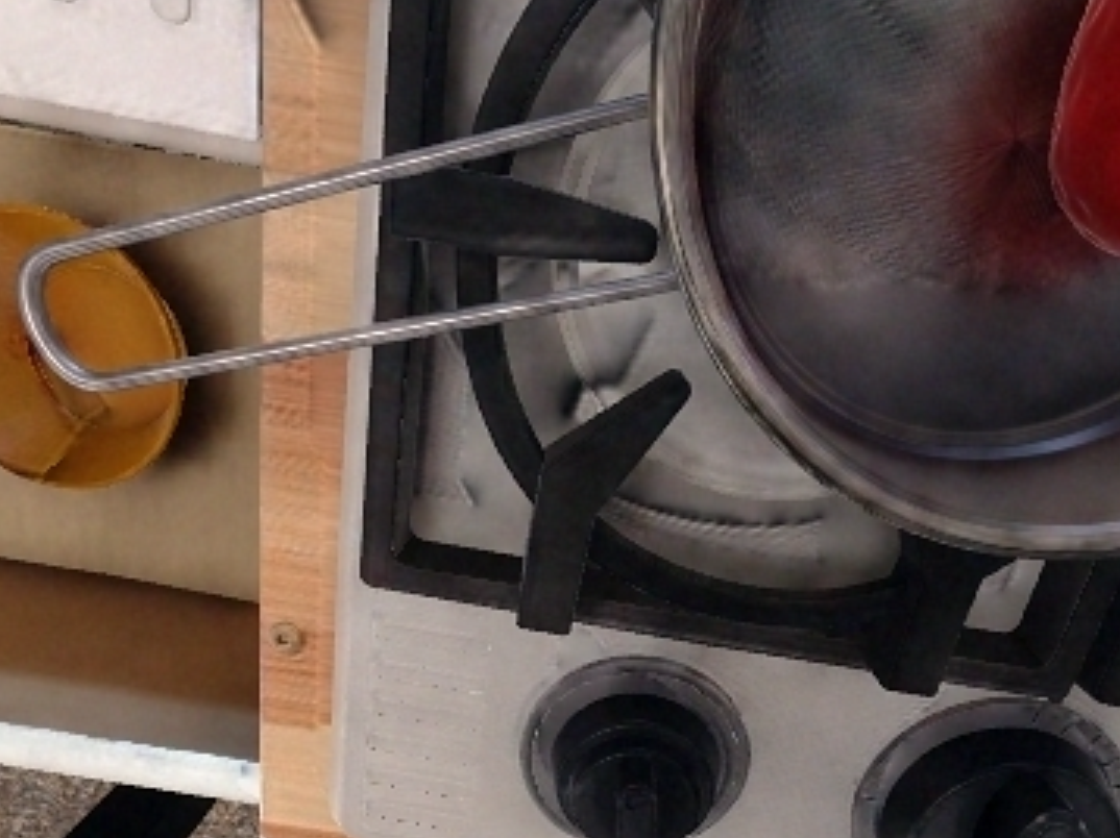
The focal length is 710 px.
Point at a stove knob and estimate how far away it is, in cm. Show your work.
Position in the image: (624, 786)
Edges: (575, 712), (693, 831)
Size in pixels = √((693 − 575)² + (831 − 712)²) = 168 px
Actual size ≈ 3.3 cm
Depth = focal length × actual size ÷ size in pixels = 710 × 3.3 ÷ 168 = 13.9 cm
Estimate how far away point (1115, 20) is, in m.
0.070
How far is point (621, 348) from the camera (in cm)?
12.0
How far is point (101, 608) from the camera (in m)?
0.240
